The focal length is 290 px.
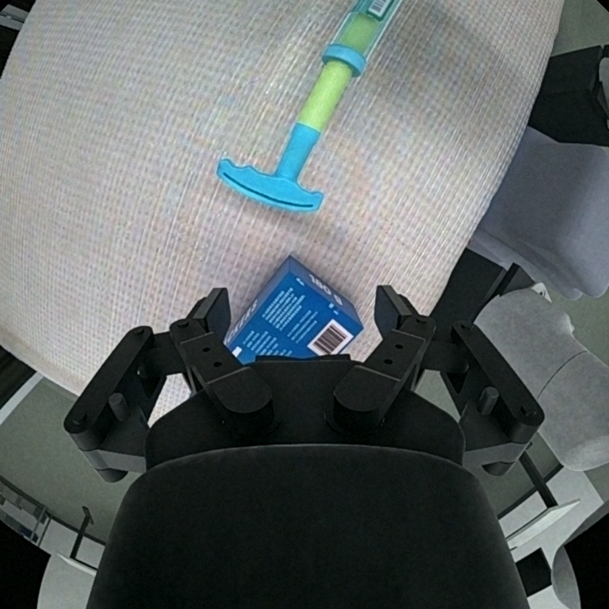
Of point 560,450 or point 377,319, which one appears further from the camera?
point 560,450

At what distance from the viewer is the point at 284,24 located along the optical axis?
0.653 ft

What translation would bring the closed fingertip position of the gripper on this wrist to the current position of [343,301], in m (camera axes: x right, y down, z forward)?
(0.043, 0.000, 0.154)

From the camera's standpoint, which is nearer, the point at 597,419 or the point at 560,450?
the point at 597,419

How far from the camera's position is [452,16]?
7.29 inches

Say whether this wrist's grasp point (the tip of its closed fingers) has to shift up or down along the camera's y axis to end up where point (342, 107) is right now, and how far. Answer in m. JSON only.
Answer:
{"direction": "up", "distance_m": 0.194}

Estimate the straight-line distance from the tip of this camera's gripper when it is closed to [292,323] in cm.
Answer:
12.4

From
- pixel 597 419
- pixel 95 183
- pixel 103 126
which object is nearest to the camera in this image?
pixel 597 419

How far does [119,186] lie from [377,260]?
0.305 m

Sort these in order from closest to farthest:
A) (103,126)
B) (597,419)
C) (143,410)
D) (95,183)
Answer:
(143,410)
(597,419)
(103,126)
(95,183)

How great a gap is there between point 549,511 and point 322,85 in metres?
2.078

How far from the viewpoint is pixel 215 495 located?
0.026 meters

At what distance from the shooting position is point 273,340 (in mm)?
286

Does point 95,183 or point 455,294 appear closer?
point 95,183

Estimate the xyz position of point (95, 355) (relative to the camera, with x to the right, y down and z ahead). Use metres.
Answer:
(-0.314, 0.077, 0.354)

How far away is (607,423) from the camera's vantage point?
0.138m

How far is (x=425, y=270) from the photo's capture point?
32.1 cm

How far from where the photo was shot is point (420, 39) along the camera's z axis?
20.5 cm

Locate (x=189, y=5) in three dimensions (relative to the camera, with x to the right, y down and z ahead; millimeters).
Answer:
(-125, -324, 176)

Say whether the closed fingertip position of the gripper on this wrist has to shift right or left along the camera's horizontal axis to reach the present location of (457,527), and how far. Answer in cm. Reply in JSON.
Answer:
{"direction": "right", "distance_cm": 1.8}

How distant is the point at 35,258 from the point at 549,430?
2.193 ft

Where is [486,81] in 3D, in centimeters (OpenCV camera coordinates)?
(21.3, -26.1, 22.1)

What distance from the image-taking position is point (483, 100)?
233mm

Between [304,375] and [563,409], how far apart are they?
0.936 ft

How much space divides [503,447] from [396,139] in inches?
11.46

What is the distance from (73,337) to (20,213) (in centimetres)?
20.3

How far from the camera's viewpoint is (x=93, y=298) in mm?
316
